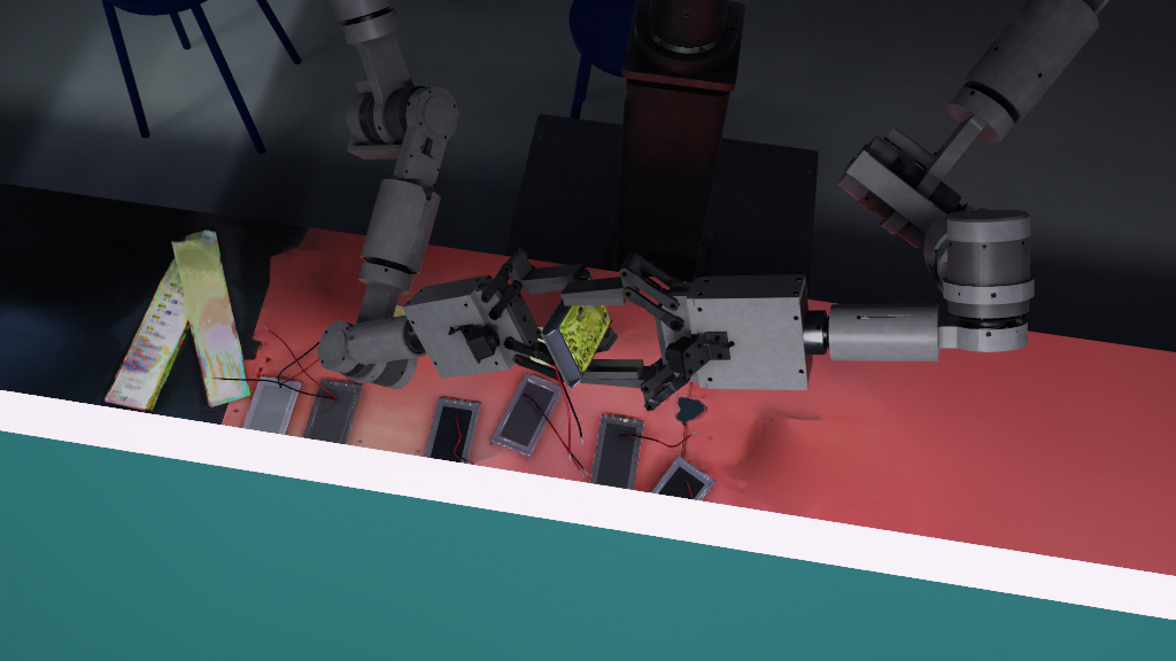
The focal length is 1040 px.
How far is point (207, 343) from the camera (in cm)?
144.8
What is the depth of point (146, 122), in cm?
255.2
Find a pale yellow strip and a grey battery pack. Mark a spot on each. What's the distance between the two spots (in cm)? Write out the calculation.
Pale yellow strip: pixel (226, 357), depth: about 144.1 cm
Grey battery pack: pixel (516, 427), depth: about 138.7 cm
Gap in the image plane: about 41.6 cm
Depth gap = 144.1 - 138.7 = 5.4 cm
Straight-line distance = sqrt(gap in the image plane^2 + depth gap^2) = sqrt(41.6^2 + 5.4^2) = 41.9 cm
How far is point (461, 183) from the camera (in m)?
2.527
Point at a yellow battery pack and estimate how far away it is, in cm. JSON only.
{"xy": [571, 344], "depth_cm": 90.8}
